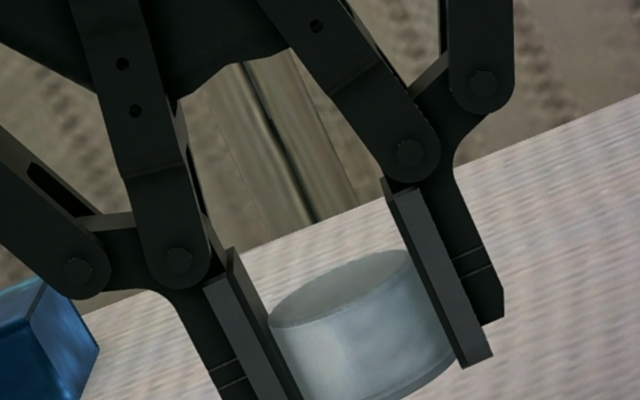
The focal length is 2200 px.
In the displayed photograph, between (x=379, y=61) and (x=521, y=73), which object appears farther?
(x=521, y=73)

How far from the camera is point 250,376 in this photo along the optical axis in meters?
0.42

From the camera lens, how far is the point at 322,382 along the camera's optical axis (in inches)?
16.72

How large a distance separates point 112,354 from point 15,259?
10.22 inches

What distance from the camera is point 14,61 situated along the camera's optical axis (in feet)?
3.48

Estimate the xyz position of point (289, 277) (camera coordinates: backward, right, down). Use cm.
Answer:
(-81.8, -1.1, 2.9)

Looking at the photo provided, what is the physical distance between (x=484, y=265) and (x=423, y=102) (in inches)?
1.35

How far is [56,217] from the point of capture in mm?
412

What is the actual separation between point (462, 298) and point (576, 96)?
615 millimetres

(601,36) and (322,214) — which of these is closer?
(601,36)

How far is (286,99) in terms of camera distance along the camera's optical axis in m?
1.08

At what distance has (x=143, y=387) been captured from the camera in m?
0.77

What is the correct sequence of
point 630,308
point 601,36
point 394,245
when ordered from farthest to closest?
point 601,36 → point 394,245 → point 630,308

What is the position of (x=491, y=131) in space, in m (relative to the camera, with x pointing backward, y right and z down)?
(-1.049, 0.082, -0.033)

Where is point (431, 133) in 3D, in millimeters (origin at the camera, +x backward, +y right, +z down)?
(-411, 21, -12)

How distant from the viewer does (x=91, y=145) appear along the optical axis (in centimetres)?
107.6

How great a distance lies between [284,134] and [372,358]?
67.3cm

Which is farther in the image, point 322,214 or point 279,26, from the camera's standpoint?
point 322,214

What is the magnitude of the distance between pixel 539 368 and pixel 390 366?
0.20m

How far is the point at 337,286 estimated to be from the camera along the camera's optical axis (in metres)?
0.43

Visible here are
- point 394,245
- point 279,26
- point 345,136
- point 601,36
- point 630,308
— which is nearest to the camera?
point 279,26

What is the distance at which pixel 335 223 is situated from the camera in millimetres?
861

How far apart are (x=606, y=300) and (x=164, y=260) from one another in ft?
0.84
